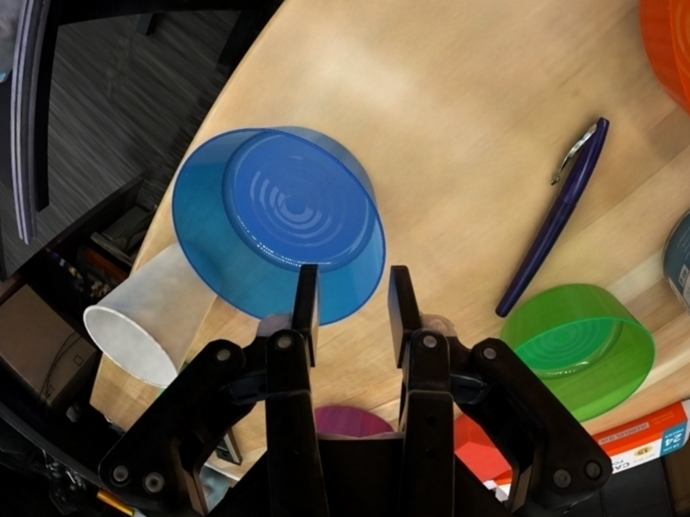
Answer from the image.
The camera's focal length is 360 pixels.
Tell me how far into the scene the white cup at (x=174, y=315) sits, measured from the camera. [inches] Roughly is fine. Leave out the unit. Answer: 8
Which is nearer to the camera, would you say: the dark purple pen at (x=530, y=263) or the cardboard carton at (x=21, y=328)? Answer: dark purple pen
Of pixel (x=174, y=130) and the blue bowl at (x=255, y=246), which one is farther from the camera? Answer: pixel (x=174, y=130)
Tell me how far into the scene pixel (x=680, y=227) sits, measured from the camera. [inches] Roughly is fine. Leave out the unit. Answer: 6
